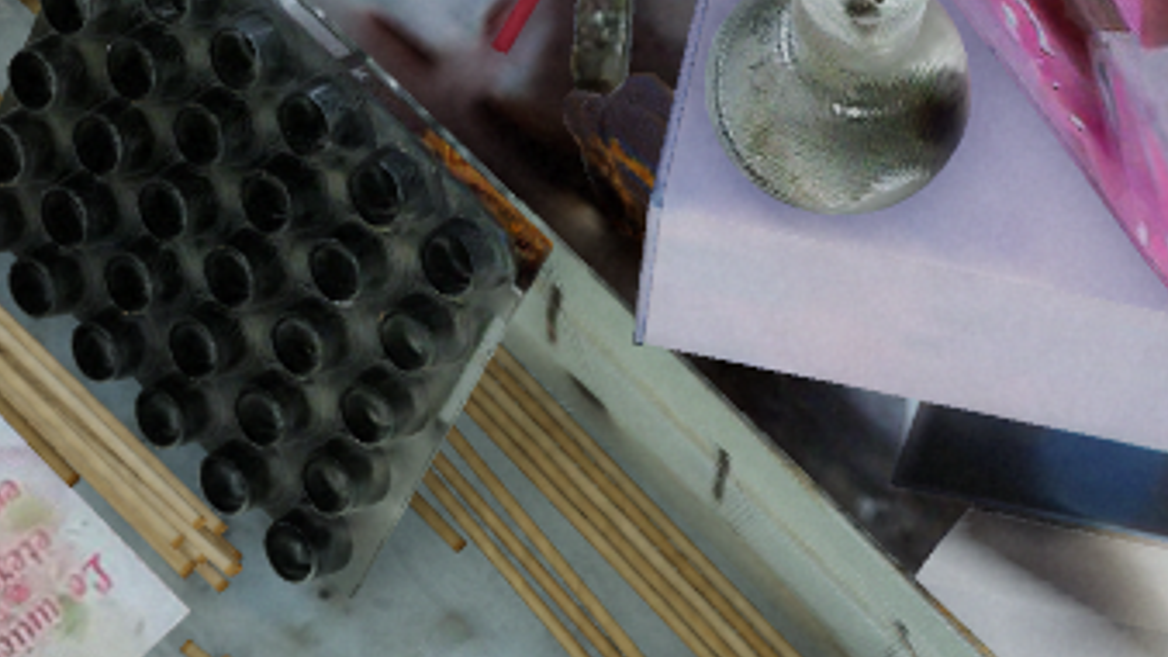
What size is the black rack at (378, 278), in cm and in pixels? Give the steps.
Actual span ~ 12.8 cm
Opposite edges: (27, 41), (445, 437)
Span in pixels = sqrt((445 - 27)**2 + (437 - 41)**2) = 576 px
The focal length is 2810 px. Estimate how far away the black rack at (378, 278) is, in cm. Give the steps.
Distance from the camera = focal length * actual span / span in pixels = 2810 * 12.8 / 576 = 62.4 cm
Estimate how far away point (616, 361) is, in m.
0.596
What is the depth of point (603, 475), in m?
0.637
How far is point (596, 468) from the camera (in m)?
0.638
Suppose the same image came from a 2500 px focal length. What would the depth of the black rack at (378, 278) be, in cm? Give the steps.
Distance from the camera = focal length * actual span / span in pixels = 2500 * 12.8 / 576 = 55.6 cm
